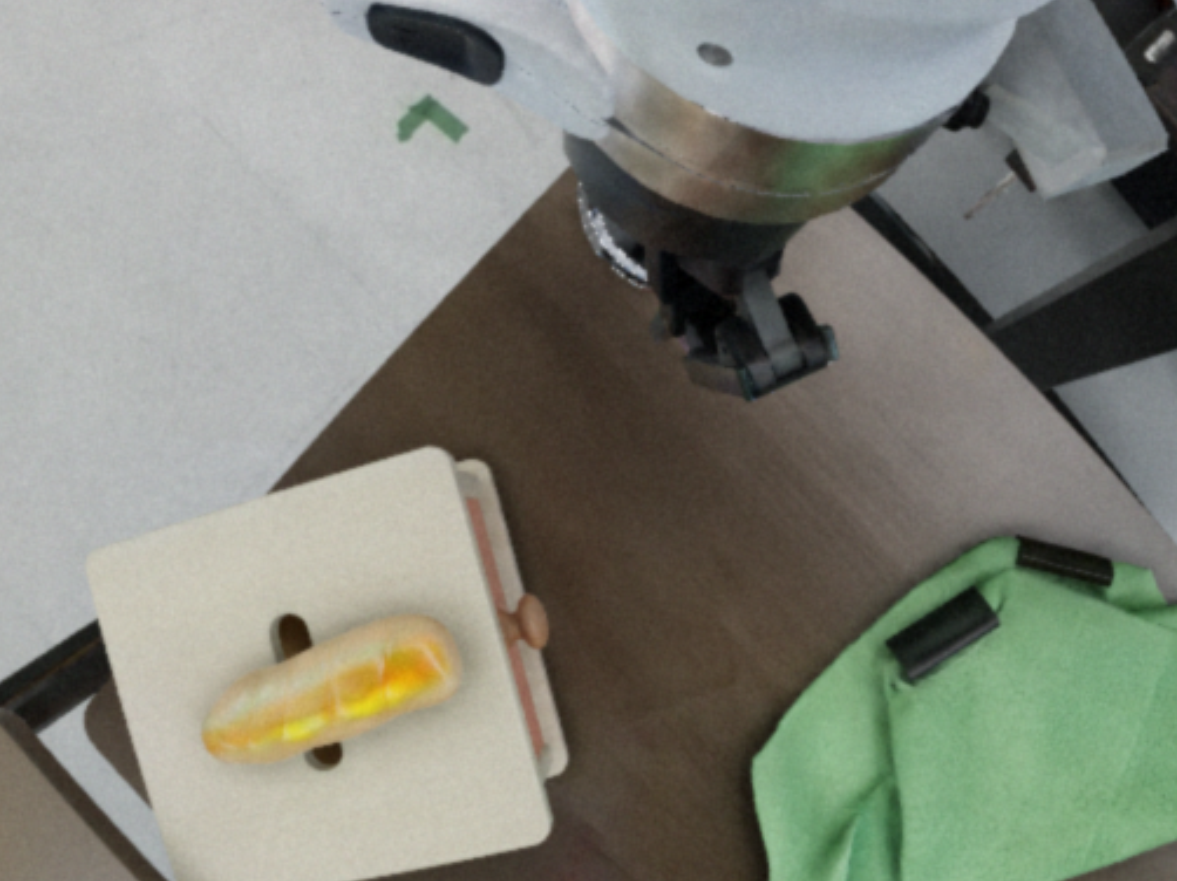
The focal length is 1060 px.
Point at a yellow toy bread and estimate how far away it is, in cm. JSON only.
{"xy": [289, 692], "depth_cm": 36.0}
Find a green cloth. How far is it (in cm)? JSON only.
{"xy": [953, 774], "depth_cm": 43.0}
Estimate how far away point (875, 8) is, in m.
0.116
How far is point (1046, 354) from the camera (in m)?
0.842
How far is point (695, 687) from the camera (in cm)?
46.5
